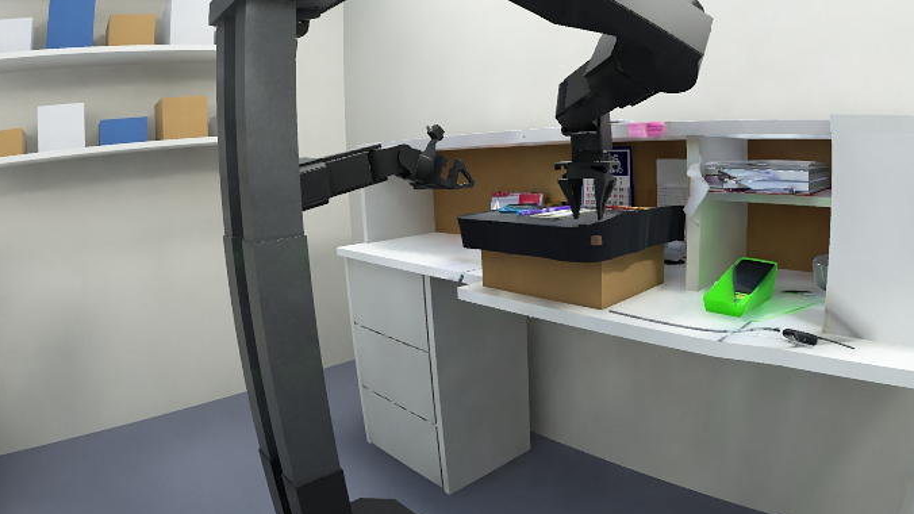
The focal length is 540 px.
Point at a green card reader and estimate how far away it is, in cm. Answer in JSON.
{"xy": [747, 273], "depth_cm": 92.9}
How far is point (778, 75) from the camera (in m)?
1.173
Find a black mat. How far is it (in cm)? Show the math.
Location: (479, 231)
Opposite edges: (461, 236), (684, 233)
Apparent size = √((684 − 461)² + (236 − 233)²) = 223 px
Real size ≈ 45.9 cm
Depth = focal length × real size ÷ apparent size = 540 × 45.9 ÷ 223 = 111.1 cm
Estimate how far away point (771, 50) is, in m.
1.173
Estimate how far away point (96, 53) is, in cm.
147.3
